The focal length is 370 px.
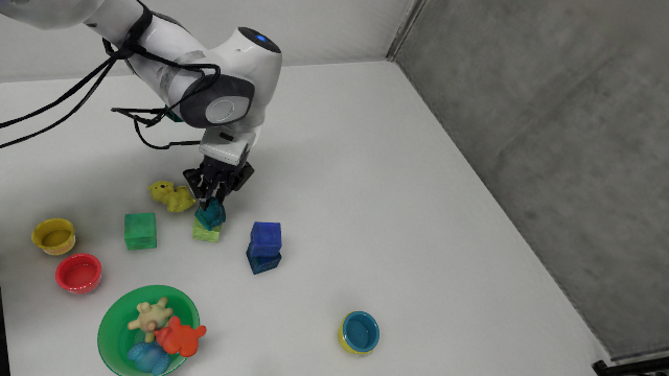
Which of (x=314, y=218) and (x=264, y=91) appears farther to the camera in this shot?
(x=314, y=218)

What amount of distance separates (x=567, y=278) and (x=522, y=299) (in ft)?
0.53

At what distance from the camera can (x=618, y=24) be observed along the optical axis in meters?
0.83

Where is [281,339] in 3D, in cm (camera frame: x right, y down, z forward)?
(-10.6, 30.5, 75.0)

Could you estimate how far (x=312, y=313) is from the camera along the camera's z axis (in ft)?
2.62

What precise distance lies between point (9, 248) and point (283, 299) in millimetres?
514

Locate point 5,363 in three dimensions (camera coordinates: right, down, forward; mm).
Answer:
(-858, 460, 975)

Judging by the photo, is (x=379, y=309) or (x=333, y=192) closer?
(x=379, y=309)

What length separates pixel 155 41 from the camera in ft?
1.62

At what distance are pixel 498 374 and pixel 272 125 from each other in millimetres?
844

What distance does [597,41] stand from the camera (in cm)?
87.2

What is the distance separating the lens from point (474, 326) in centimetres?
91.4

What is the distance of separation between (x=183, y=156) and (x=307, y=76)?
20.13 inches

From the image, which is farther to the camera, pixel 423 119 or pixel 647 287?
pixel 423 119

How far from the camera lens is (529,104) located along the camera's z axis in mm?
1039

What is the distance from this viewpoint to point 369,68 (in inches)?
53.76

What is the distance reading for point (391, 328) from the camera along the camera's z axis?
84.0cm
